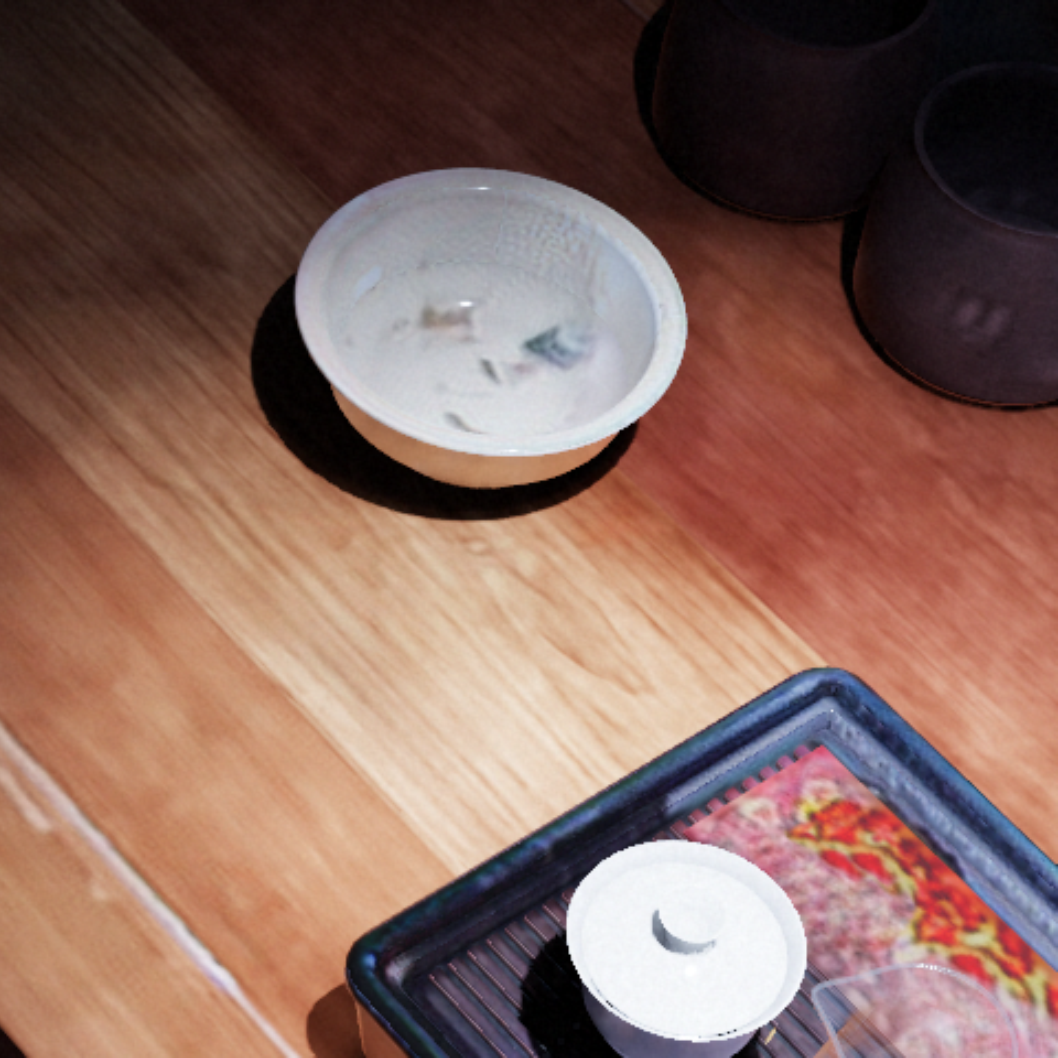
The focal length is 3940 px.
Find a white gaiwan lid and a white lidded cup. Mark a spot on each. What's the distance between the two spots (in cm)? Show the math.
White gaiwan lid: at (644, 955), depth ≈ 143.7 cm
White lidded cup: at (618, 1028), depth ≈ 144.1 cm
Offset across the image ≈ 2.9 cm
Depth offset = 144.1 − 143.7 = 0.4 cm
Total distance = √(offset across the image² + depth offset²) = √(2.9² + 0.4²) = 2.9 cm
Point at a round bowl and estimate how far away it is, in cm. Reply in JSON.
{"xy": [510, 373], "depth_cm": 175.9}
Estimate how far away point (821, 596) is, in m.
1.70
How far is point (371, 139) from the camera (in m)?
1.86
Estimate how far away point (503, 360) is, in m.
1.76
